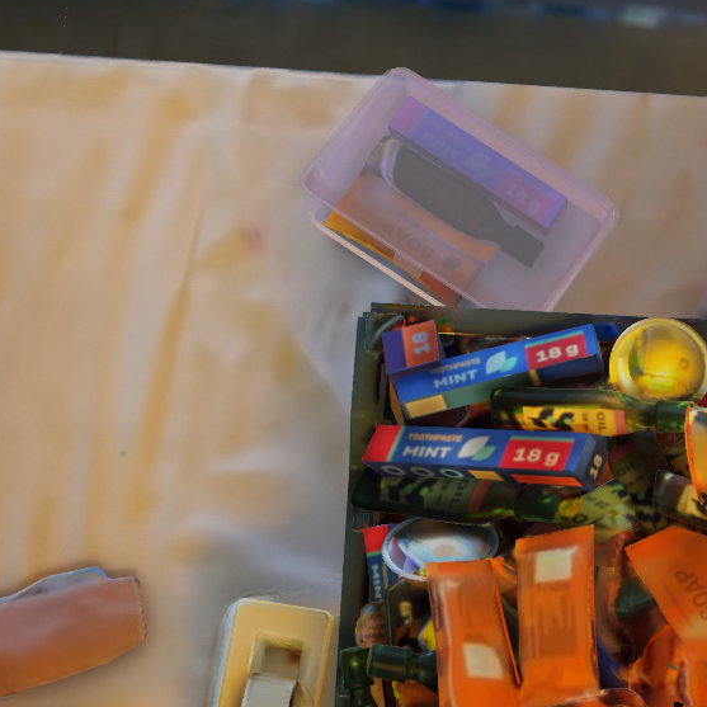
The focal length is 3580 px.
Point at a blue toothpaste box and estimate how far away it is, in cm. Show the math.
Position in the image: (455, 455)
Endpoints: (367, 448), (605, 463)
Apparent size = sqrt((605 - 367)^2 + (463 - 448)^2) = 238 px
True size ≈ 12.9 cm
Depth = focal length * true size / apparent size = 3580 * 12.9 / 238 = 194.0 cm
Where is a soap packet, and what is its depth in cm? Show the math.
Position in the image: (559, 575)
Endpoints: (517, 617), (593, 614)
Apparent size = sqrt((593 - 517)^2 + (617 - 614)^2) = 76 px
True size ≈ 4.1 cm
Depth = focal length * true size / apparent size = 3580 * 4.1 / 76 = 193.1 cm
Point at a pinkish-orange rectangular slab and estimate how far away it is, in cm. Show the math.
Position in the image: (0, 651)
Endpoints: (41, 578), (72, 673)
Apparent size = sqrt((72 - 41)^2 + (673 - 578)^2) = 100 px
True size ≈ 6.0 cm
Depth = focal length * true size / apparent size = 3580 * 6.0 / 100 = 214.8 cm
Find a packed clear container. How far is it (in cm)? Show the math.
Position in the image: (382, 183)
Endpoints: (335, 130), (570, 283)
Apparent size = sqrt((570 - 335)^2 + (283 - 130)^2) = 280 px
True size ≈ 16.6 cm
Depth = focal length * true size / apparent size = 3580 * 16.6 / 280 = 212.2 cm
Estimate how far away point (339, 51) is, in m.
2.92
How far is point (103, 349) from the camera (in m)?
2.18
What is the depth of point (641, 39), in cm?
288.9
